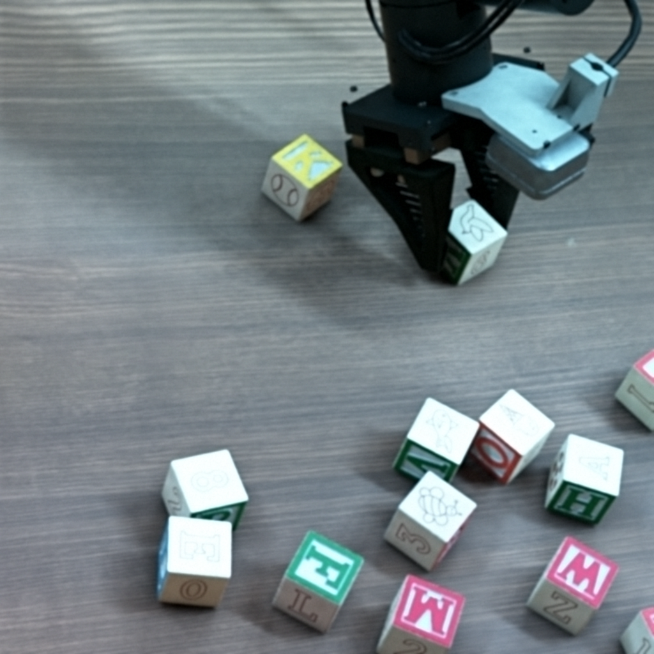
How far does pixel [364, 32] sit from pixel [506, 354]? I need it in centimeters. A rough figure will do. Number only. 26
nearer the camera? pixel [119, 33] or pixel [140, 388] pixel [140, 388]
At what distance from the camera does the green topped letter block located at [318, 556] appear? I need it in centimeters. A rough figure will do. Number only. 87
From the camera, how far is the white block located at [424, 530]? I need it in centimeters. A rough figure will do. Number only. 89
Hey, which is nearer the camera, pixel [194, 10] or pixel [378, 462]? pixel [378, 462]
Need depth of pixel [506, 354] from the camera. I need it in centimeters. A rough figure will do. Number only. 101
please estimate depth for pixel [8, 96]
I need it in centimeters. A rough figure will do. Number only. 104
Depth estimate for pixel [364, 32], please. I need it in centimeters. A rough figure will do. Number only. 115
